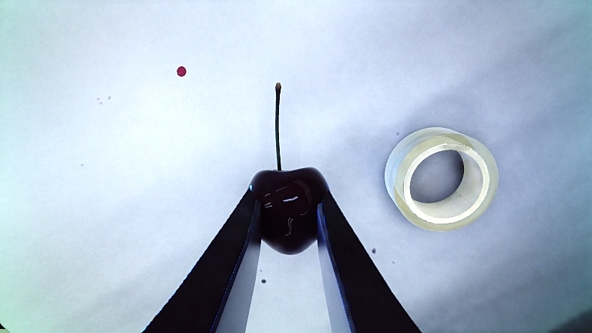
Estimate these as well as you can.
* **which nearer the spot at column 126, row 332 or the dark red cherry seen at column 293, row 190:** The dark red cherry seen at column 293, row 190
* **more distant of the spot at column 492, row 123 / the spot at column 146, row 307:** The spot at column 146, row 307
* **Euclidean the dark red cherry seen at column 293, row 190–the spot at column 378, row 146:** 6.2cm
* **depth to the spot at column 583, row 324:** 17.0cm
